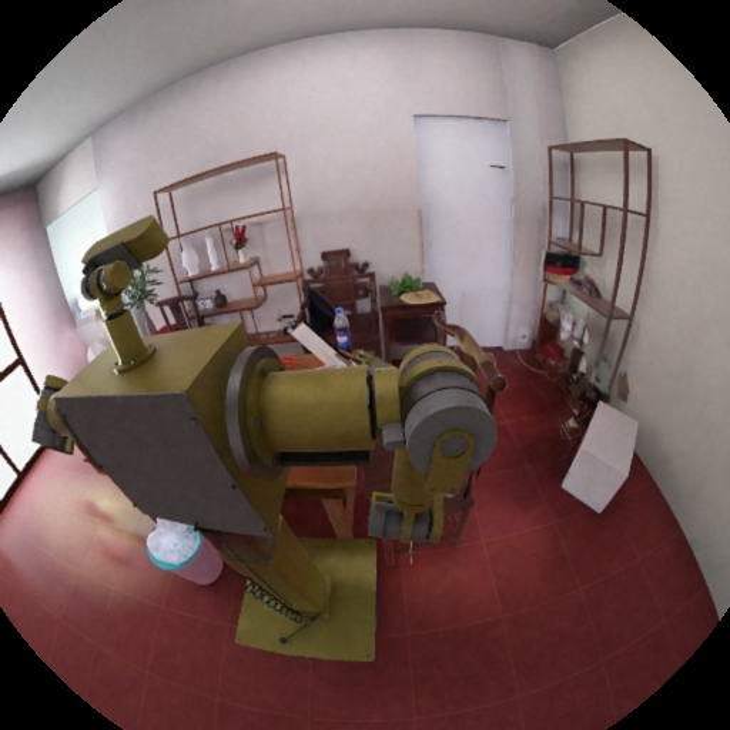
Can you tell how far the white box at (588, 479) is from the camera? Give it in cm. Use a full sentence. In this image, the depth of the white box at (588, 479) is roughly 118.1 cm.
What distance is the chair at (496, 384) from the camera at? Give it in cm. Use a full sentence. The chair at (496, 384) sits 65.4 cm from the camera.
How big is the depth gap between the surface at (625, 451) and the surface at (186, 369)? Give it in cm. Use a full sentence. Subtracting the depth of the surface at (186, 369) from that of the surface at (625, 451) gives 79.0 cm.
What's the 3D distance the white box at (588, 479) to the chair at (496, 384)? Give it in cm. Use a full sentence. The direct distance between the white box at (588, 479) and the chair at (496, 384) works out to 113.7 cm.
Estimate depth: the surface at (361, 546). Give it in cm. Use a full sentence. Measured from the camera, the surface at (361, 546) is 103.2 cm away.
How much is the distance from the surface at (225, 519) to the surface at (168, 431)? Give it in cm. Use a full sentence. The straight-line distance between the surface at (225, 519) and the surface at (168, 431) is 19.3 cm.
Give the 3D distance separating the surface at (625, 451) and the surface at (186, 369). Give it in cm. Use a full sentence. The segment joining the surface at (625, 451) and the surface at (186, 369) has a length of 175.8 cm.
